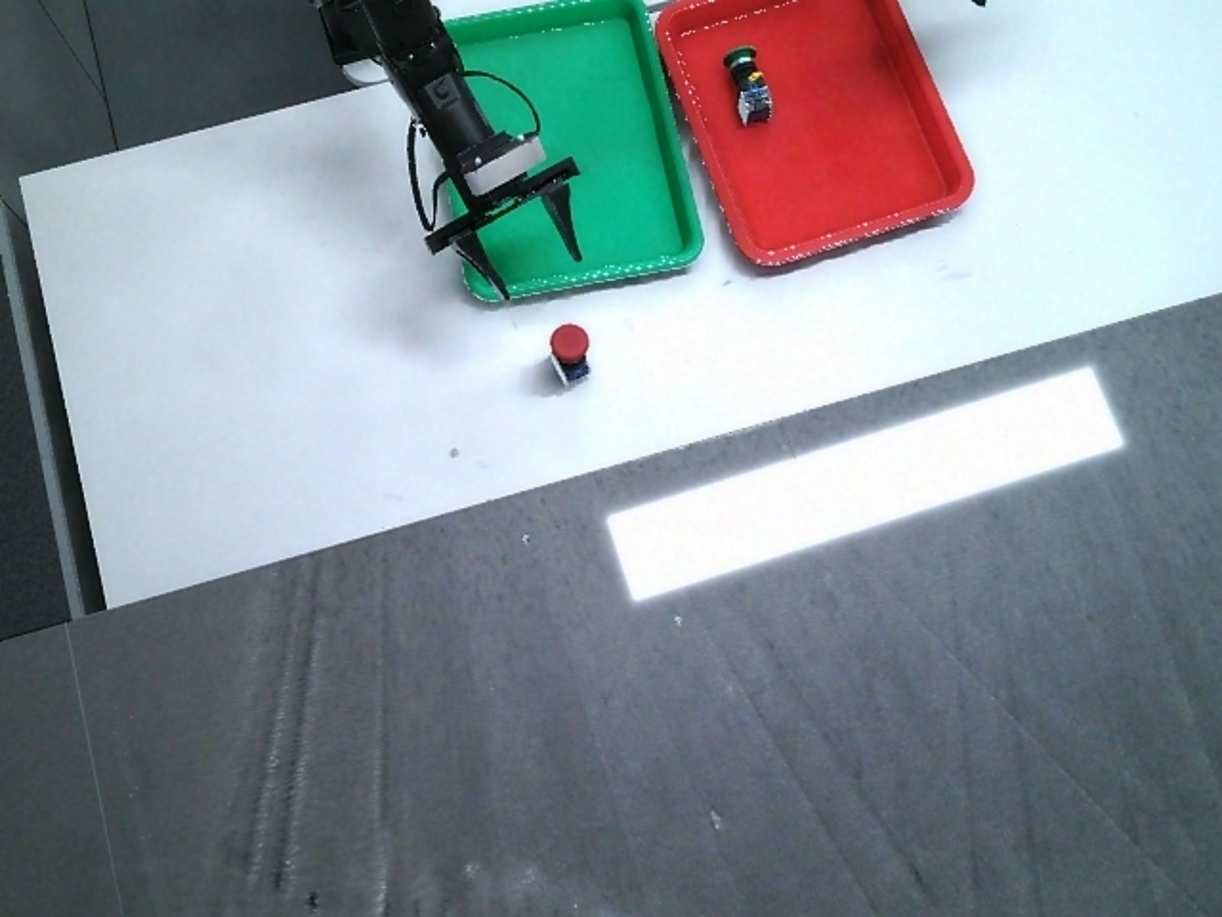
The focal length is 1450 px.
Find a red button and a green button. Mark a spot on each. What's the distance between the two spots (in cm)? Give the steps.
Red button: pixel (571, 350), depth ≈ 138.6 cm
Green button: pixel (745, 62), depth ≈ 151.5 cm
Offset in the image plane ≈ 35.9 cm
Depth offset = 151.5 - 138.6 = 12.9 cm
Total distance = sqrt(offset in the image plane^2 + depth offset^2) = sqrt(35.9^2 + 12.9^2) = 38.1 cm
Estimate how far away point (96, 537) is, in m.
1.412
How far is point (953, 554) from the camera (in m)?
1.315
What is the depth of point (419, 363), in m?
1.462
